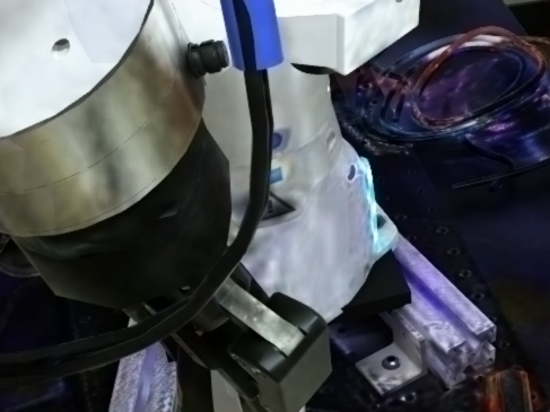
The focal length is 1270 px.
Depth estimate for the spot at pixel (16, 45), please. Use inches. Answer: 12.2
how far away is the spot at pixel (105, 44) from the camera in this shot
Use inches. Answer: 12.8
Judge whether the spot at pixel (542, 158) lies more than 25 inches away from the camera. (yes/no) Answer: yes
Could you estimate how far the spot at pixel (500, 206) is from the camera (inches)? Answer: 40.2
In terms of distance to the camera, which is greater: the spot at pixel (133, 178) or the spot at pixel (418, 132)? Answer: spot at pixel (418, 132)
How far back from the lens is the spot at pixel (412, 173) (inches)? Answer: 41.3
